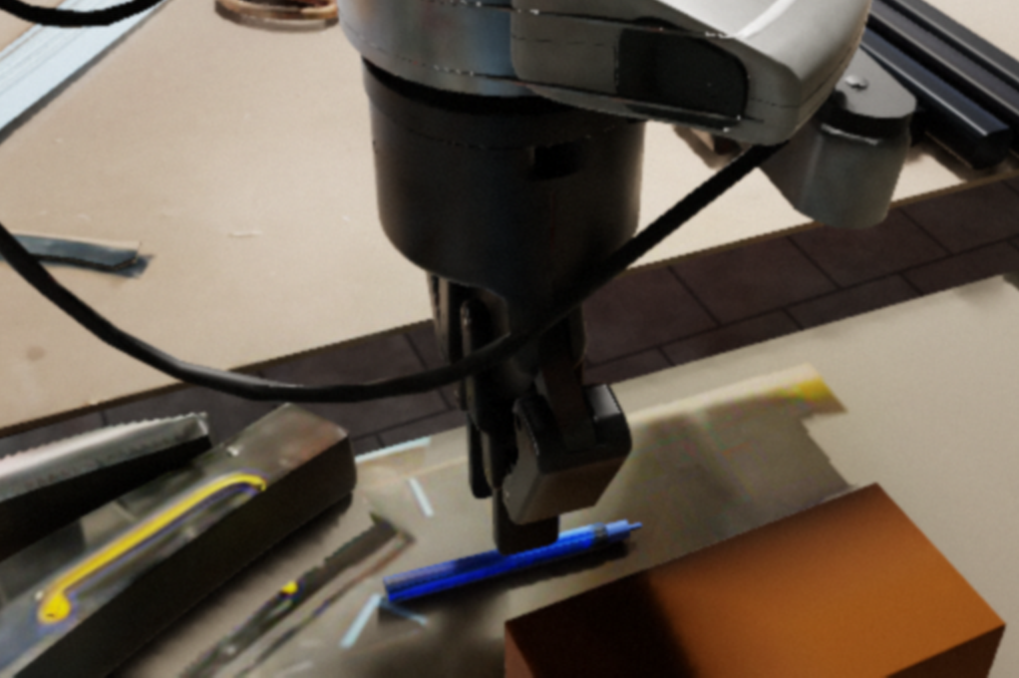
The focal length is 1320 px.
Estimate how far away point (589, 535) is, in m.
0.48
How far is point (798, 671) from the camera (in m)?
0.38
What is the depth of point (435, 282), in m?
0.44
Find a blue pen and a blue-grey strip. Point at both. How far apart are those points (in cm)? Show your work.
Blue pen: pixel (585, 535), depth ≈ 47.6 cm
Blue-grey strip: pixel (46, 246), depth ≈ 55.5 cm
Offset in the image plane ≈ 25.1 cm
Depth offset = 55.5 - 47.6 = 7.9 cm
Distance = sqrt(offset in the image plane^2 + depth offset^2) = sqrt(25.1^2 + 7.9^2) = 26.3 cm
